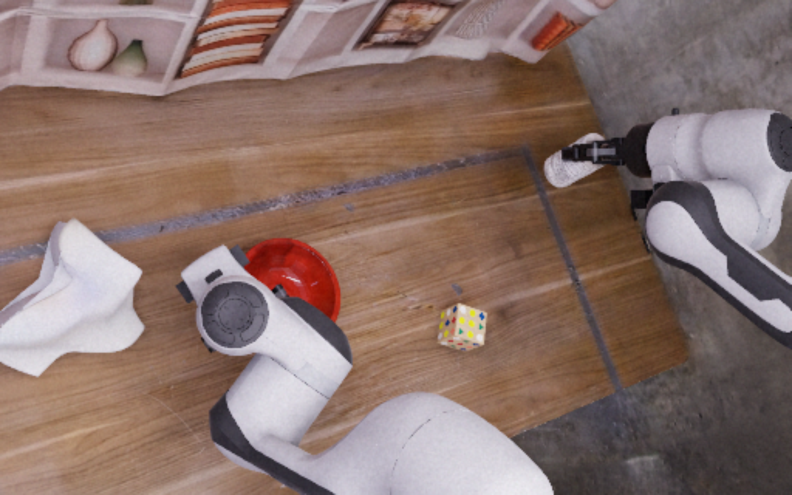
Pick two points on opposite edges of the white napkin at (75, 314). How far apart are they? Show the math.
Physical size ≈ 18.5 cm
Edge pixels: (37, 375), (115, 252)
Size in pixels = sqrt((115 - 37)^2 + (375 - 252)^2) = 146 px
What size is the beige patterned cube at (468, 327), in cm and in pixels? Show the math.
Physical size ≈ 7.7 cm
Edge pixels: (439, 324), (485, 330)
Size in pixels = sqrt((485 - 439)^2 + (330 - 324)^2) = 46 px
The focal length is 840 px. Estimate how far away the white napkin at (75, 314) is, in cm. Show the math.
Distance from the camera = focal length * physical size / size in pixels = 840 * 18.5 / 146 = 106.4 cm
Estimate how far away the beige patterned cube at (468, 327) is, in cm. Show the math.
Distance from the camera = focal length * physical size / size in pixels = 840 * 7.7 / 46 = 140.6 cm
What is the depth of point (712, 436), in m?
1.672
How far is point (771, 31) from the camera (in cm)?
143.4
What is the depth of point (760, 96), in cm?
147.0
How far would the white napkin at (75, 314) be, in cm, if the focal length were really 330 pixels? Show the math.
Distance from the camera = focal length * physical size / size in pixels = 330 * 18.5 / 146 = 41.8 cm
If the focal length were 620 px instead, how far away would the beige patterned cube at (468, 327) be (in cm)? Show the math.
Distance from the camera = focal length * physical size / size in pixels = 620 * 7.7 / 46 = 103.8 cm
